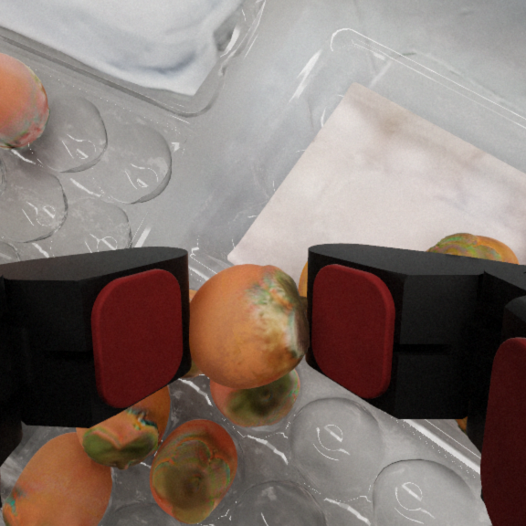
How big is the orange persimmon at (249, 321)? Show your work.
True span ~ 3.9 cm
Edges: (249, 264), (249, 388)
Apparent span = 388 - 264 = 124 px
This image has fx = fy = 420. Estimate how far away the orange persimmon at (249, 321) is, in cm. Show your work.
Distance from the camera = focal length * true span / apparent span = 420 * 3.9 / 124 = 13.2 cm
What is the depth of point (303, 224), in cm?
23.5
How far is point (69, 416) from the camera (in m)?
0.105
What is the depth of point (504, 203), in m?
0.225
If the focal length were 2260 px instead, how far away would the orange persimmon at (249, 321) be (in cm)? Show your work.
Distance from the camera = focal length * true span / apparent span = 2260 * 3.9 / 124 = 71.1 cm
